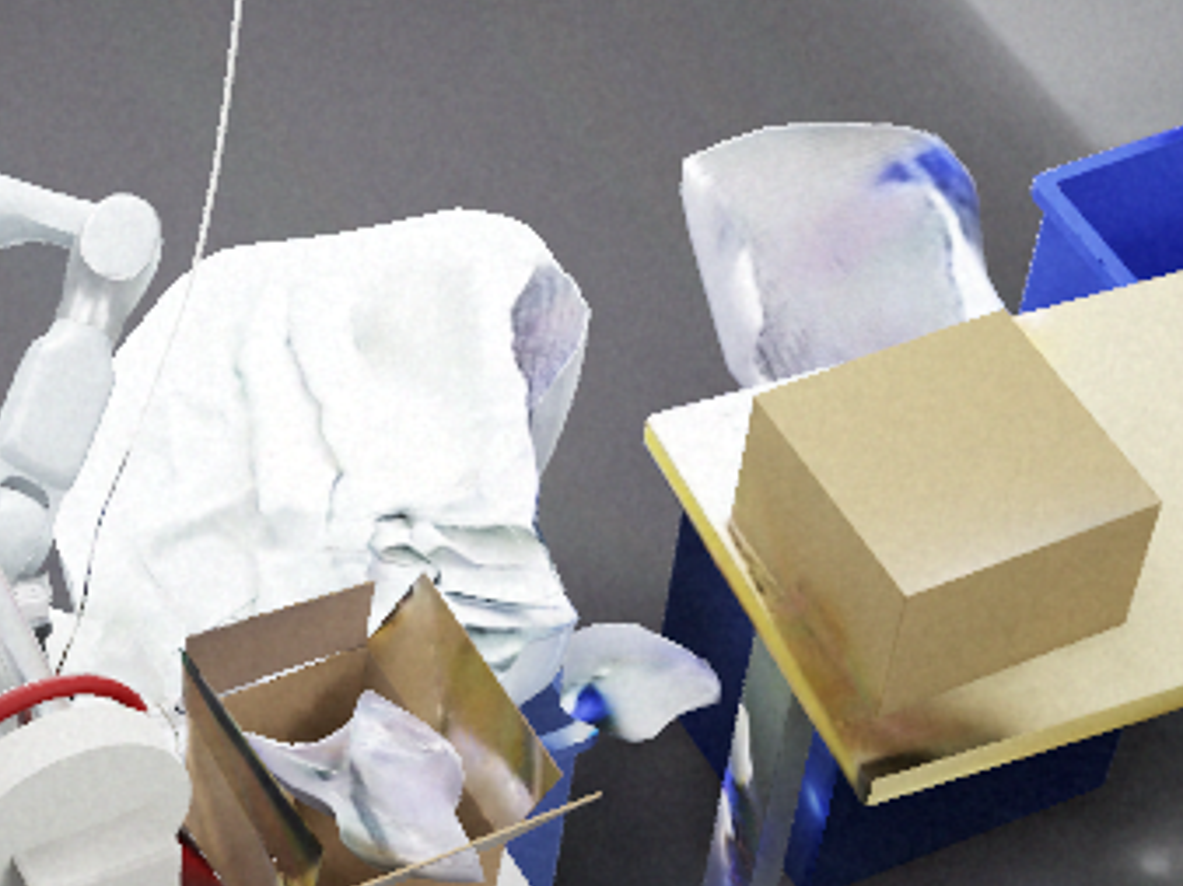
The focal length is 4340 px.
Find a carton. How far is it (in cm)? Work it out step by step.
Pixel: (918, 495)
Opposite edges: (770, 573), (1116, 442)
Span in the image = √((1116 - 770)² + (573 - 442)²) = 370 px
Real span ≈ 41.5 cm
Distance = focal length · real span / span in the image = 4340 · 41.5 / 370 = 486.8 cm
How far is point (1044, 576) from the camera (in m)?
4.810
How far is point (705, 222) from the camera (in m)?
5.667
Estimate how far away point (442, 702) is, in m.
4.578
